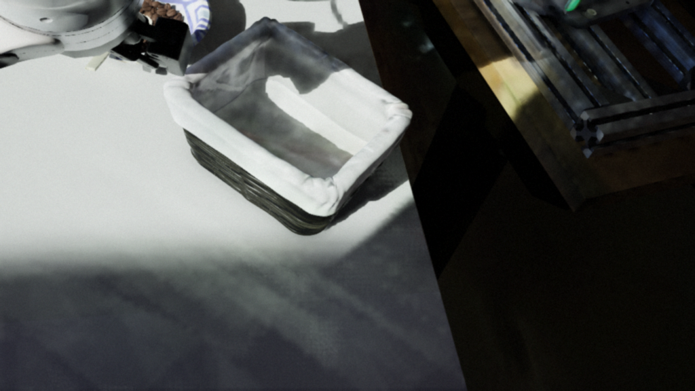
**Question:** Is the spot at pixel [452, 15] less than 80 inches out from the lens?
**Answer:** Yes.

**Question:** Is the spot at pixel [286, 120] less than 10 inches out from the lens?
**Answer:** No.

**Question:** Is the spot at pixel [57, 231] less than 10 inches out from the lens?
**Answer:** No.

